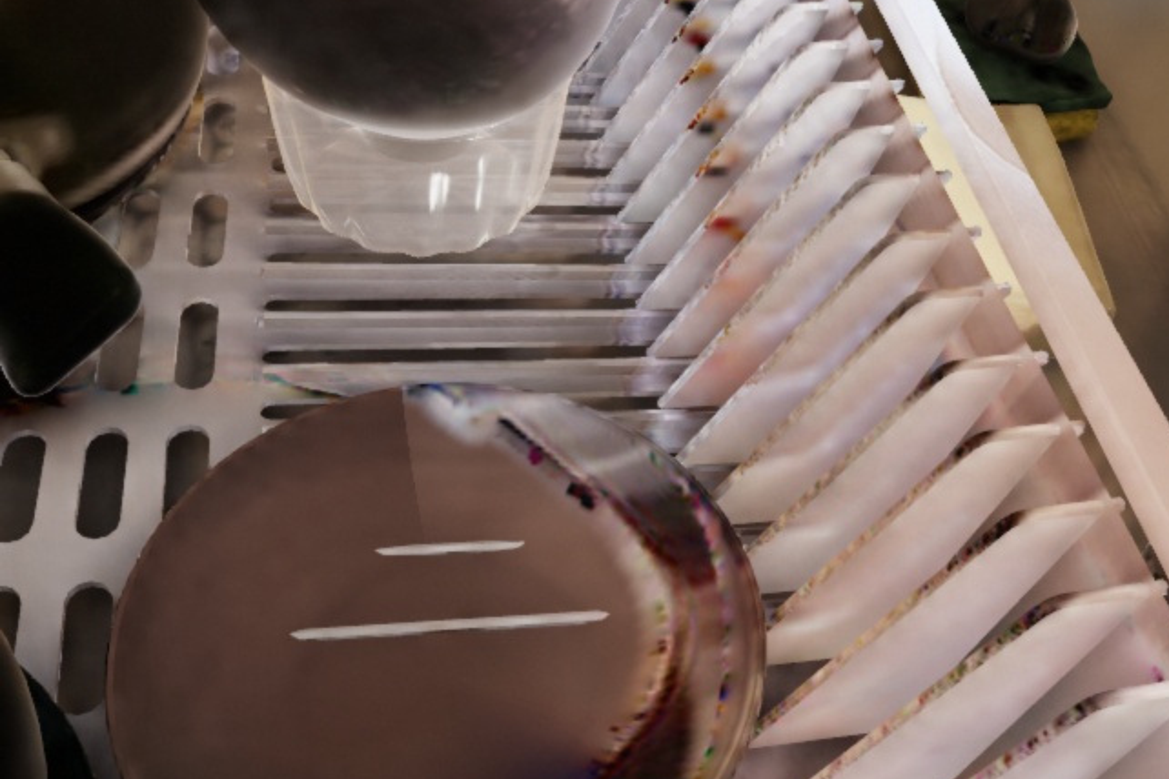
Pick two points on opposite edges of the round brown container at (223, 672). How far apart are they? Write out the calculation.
Real span ≈ 12.5 cm
Edges: (122, 592), (759, 592)
Span in the image = 759 - 122 = 637 px
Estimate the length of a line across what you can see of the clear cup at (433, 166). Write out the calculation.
Real span ≈ 6.8 cm
Edges: (284, 166), (551, 167)
Span in the image = sqrt((551 - 284)^2 + (167 - 166)^2) = 267 px
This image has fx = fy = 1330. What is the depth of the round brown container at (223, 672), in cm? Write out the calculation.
Depth = focal length * real span / span in the image = 1330 * 12.5 / 637 = 26.1 cm
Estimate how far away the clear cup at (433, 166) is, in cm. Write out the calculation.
Depth = focal length * real span / span in the image = 1330 * 6.8 / 267 = 33.9 cm
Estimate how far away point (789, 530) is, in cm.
28.1
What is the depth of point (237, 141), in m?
0.378
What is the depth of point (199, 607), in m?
0.265
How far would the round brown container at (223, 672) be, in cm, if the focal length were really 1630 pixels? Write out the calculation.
Depth = focal length * real span / span in the image = 1630 * 12.5 / 637 = 32.0 cm
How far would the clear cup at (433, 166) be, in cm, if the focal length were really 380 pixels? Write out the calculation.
Depth = focal length * real span / span in the image = 380 * 6.8 / 267 = 9.7 cm
